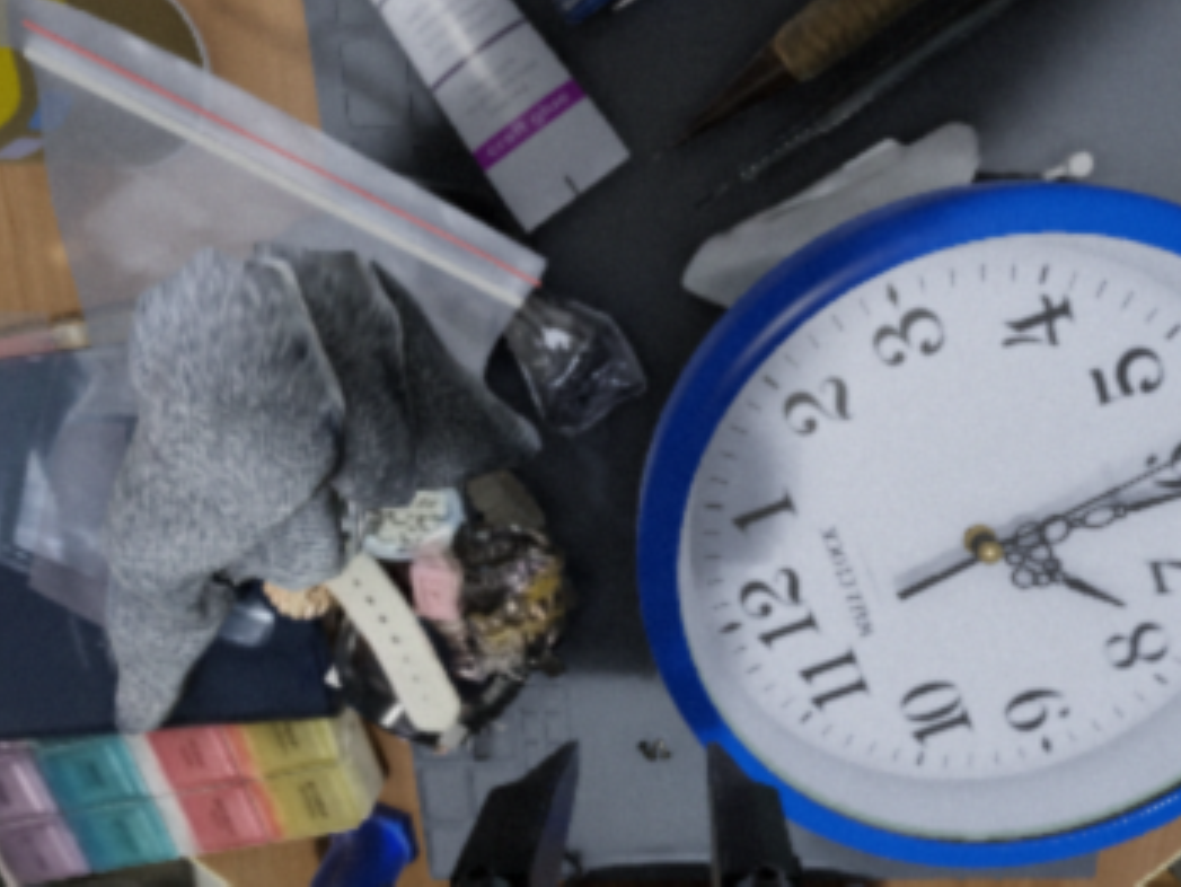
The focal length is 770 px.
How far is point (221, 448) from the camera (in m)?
0.20
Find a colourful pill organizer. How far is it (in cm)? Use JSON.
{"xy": [21, 804], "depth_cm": 30.5}
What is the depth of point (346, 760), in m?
0.30
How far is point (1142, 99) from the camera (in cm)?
26.0
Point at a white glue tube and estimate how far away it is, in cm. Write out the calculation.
Location: (546, 154)
Edge pixels: (420, 74), (517, 9)
Size in the image = √((517 − 420)² + (74 − 9)²) = 117 px
Actual size ≈ 3.7 cm
Depth = focal length × actual size ÷ size in the image = 770 × 3.7 ÷ 117 = 24.4 cm
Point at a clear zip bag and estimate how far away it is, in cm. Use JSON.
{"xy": [174, 184], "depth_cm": 20.0}
